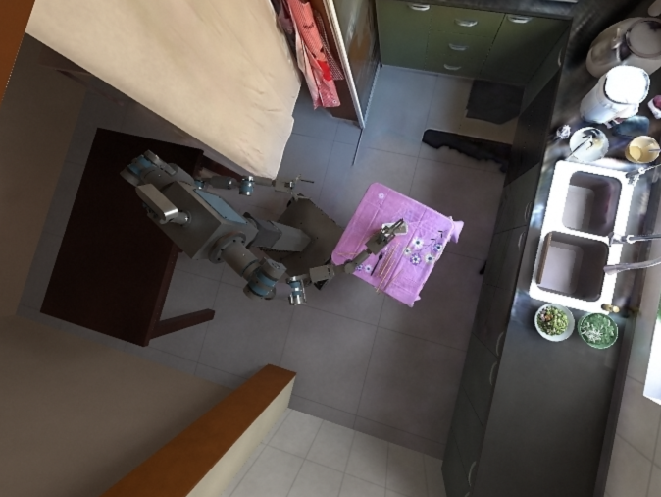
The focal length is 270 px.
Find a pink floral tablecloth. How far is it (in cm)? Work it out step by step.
Position in the image: (435, 226)
Endpoints: (373, 285), (419, 202)
Size in the image = sqrt((419 - 373)^2 + (285 - 202)^2) = 95 px
True size: about 61.8 cm
Depth = focal length * true size / size in the image = 270 * 61.8 / 95 = 175.6 cm
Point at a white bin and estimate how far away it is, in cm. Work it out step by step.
Position in the image: (603, 104)
Endpoints: (598, 81), (636, 113)
Size in the image = sqrt((636 - 598)^2 + (113 - 81)^2) = 50 px
True size: about 25.0 cm
Depth = focal length * true size / size in the image = 270 * 25.0 / 50 = 135.0 cm
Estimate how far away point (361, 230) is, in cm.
182.9
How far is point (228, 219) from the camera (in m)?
1.13
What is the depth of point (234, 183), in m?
1.49
